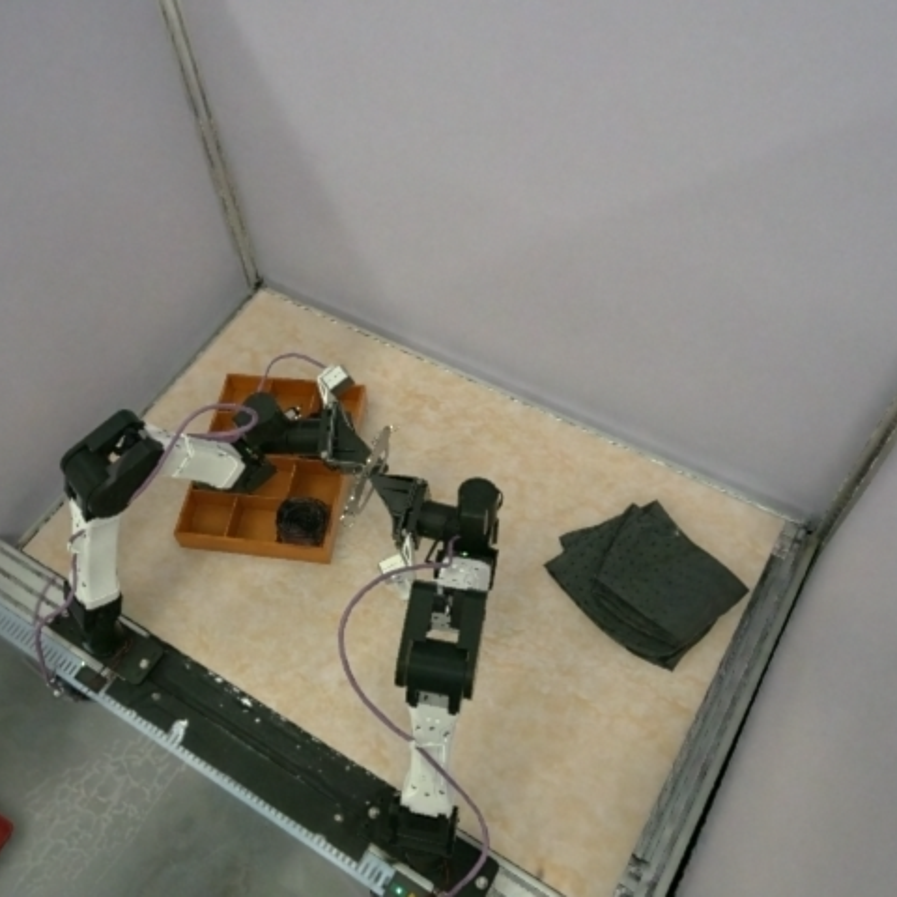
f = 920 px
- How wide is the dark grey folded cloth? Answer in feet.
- roughly 0.8 feet
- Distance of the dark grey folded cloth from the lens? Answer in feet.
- roughly 4.6 feet
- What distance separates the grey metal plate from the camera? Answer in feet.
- roughly 4.4 feet
